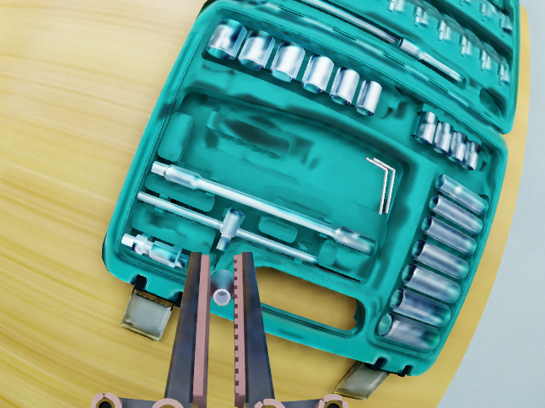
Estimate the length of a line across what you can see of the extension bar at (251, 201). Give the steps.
Physical span ≈ 14.2 cm
Edges: (152, 165), (374, 246)
Span in pixels = √((374 − 152)² + (246 − 165)²) = 236 px
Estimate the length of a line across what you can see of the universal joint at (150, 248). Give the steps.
Physical span ≈ 4.1 cm
Edges: (122, 238), (186, 262)
Span in pixels = √((186 − 122)² + (262 − 238)²) = 68 px
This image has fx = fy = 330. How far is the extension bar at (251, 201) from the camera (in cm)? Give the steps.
Depth = focal length × physical span ÷ span in pixels = 330 × 14.2 ÷ 236 = 19.9 cm
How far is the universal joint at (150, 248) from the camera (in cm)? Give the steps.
Depth = focal length × physical span ÷ span in pixels = 330 × 4.1 ÷ 68 = 19.9 cm
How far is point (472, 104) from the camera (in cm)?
18.4
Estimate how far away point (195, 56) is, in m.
0.186
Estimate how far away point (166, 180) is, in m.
0.195
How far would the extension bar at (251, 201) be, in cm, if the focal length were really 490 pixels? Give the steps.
Depth = focal length × physical span ÷ span in pixels = 490 × 14.2 ÷ 236 = 29.5 cm
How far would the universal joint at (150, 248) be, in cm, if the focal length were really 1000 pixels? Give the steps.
Depth = focal length × physical span ÷ span in pixels = 1000 × 4.1 ÷ 68 = 60.3 cm
